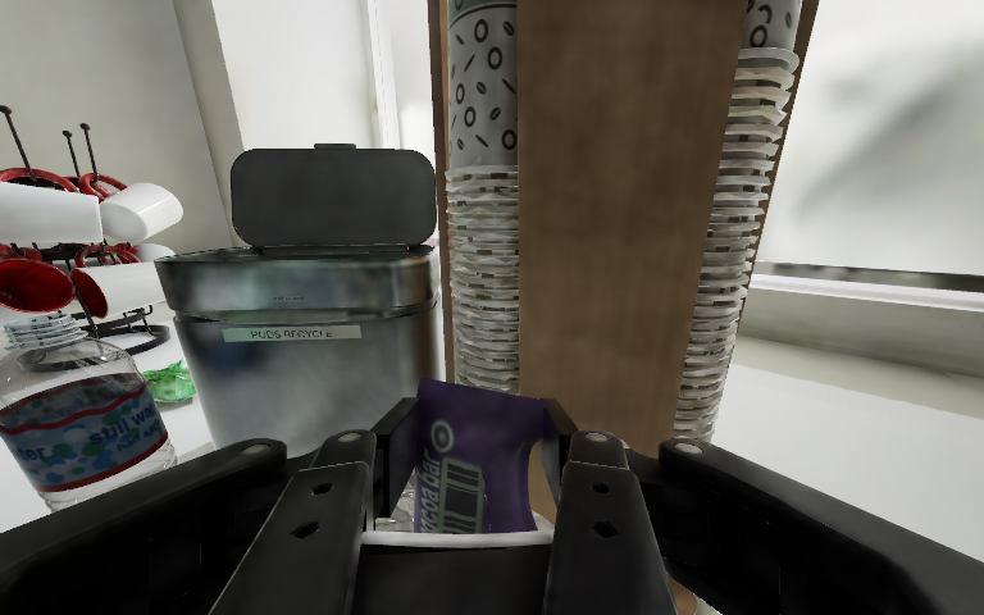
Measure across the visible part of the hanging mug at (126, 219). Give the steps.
Real span: about 11.2 cm
Edges: (122, 240), (133, 184)
Span in pixels = sqrt((133 - 122)^2 + (240 - 184)^2) = 57 px
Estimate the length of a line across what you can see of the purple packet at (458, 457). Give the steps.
Real span: about 3.9 cm
Edges: (416, 454), (528, 462)
Span in pixels = sqrt((528 - 416)^2 + (462 - 454)^2) = 112 px
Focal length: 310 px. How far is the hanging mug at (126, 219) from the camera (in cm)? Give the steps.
Distance = focal length * real span / span in pixels = 310 * 11.2 / 57 = 60.9 cm
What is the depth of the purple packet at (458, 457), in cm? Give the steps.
Distance = focal length * real span / span in pixels = 310 * 3.9 / 112 = 10.8 cm
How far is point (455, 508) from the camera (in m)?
0.101
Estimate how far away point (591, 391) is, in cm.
18.6
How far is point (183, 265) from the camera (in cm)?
25.9
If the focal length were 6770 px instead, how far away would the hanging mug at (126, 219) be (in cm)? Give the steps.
Distance = focal length * real span / span in pixels = 6770 * 11.2 / 57 = 1330.2 cm
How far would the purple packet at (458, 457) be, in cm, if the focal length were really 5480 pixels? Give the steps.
Distance = focal length * real span / span in pixels = 5480 * 3.9 / 112 = 190.8 cm
